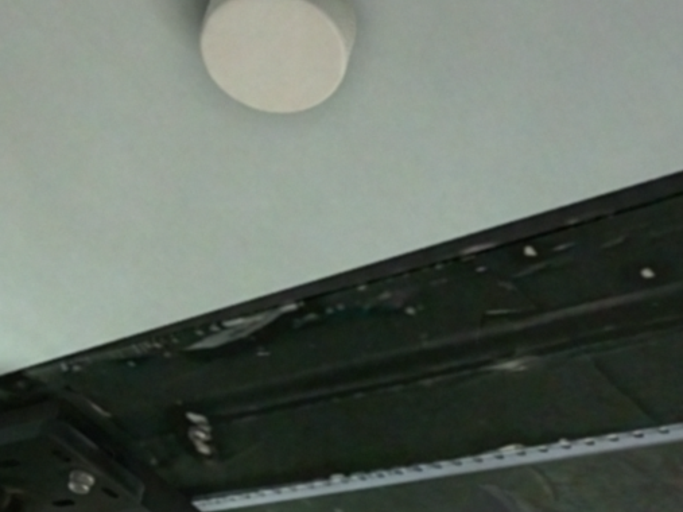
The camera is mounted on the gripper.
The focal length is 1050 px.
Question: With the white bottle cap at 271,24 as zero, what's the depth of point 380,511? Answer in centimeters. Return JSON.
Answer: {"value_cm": 23.1}

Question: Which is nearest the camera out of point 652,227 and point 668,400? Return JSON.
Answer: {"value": "point 652,227"}

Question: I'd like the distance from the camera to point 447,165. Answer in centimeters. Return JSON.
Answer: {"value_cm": 34.4}

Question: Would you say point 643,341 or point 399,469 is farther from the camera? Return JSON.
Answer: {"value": "point 399,469"}

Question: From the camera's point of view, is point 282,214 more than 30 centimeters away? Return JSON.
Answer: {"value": true}

